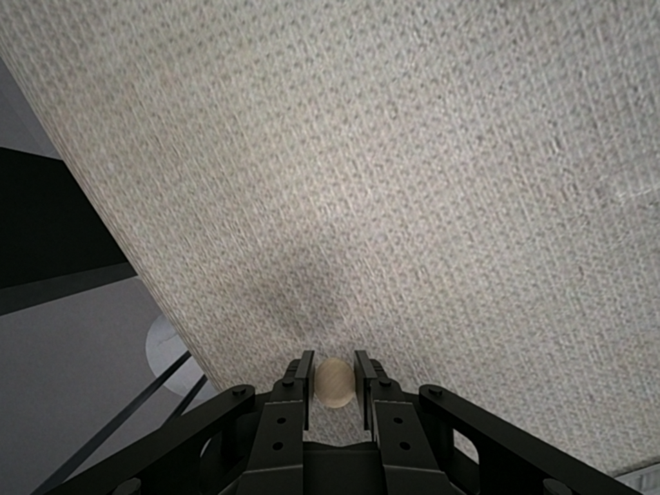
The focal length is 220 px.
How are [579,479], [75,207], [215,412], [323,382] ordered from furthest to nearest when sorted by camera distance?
[75,207]
[323,382]
[215,412]
[579,479]

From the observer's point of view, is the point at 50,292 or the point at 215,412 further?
the point at 50,292

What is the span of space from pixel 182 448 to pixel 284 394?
3.3 cm

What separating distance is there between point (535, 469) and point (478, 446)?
0.014m

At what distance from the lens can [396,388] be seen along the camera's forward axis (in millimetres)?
88

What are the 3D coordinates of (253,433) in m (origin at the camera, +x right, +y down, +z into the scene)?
(-0.028, 0.068, 0.081)

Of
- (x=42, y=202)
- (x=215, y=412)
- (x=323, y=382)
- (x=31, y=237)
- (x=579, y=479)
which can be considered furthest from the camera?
(x=42, y=202)

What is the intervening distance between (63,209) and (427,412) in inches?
15.20

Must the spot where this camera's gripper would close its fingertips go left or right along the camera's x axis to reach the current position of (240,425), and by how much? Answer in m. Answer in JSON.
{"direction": "left", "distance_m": 0.035}

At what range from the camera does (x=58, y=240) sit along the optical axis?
22.9cm

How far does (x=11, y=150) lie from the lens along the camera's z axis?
22.5 cm

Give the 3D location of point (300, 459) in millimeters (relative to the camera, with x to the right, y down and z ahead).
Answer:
(-7, 48, 50)

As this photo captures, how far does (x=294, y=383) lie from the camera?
0.301 feet

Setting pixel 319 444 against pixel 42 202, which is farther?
pixel 42 202

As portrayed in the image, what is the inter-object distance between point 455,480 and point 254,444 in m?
0.067

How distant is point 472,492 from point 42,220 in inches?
15.11

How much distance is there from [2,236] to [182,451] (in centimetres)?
28.6

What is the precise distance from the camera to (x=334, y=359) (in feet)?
0.440

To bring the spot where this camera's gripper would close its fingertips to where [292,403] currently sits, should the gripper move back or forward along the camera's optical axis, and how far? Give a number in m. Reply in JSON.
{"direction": "back", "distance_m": 0.057}

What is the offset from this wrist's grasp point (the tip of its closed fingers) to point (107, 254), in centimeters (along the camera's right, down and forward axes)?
(-27.5, -6.3, 14.2)

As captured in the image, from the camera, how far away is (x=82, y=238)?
25.2 centimetres

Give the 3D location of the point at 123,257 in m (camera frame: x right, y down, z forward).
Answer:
(-0.269, 0.013, 0.287)

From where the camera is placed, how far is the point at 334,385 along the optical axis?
12.4 cm

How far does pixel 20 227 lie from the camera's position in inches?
8.10

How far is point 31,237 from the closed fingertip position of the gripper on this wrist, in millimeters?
310

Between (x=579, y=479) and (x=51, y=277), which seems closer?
(x=579, y=479)

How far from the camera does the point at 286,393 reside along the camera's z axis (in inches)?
3.33
